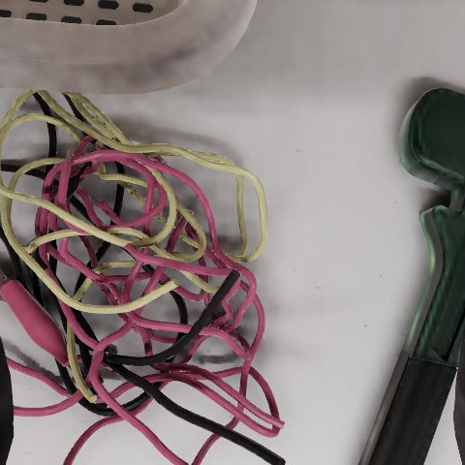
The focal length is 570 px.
| fingertip plane to the yellow cable @ (155, 147) | 14cm |
| end-effector offset to point (219, 132) | left by 2cm, up by 1cm, forward by 21cm |
| gripper line to the yellow cable @ (155, 147), vertical (wrist cam) | up by 1cm |
| TCP to the green pipe wrench @ (463, 164) along tool axis | 19cm |
| the black cable @ (150, 391) L/R of the jaws | left |
| tool tip to point (231, 460) | 20cm |
| the black cable @ (150, 391) offset from the gripper tips along pointing direction | 11cm |
| point (332, 48) forward distance from tips along the approach axis | 23cm |
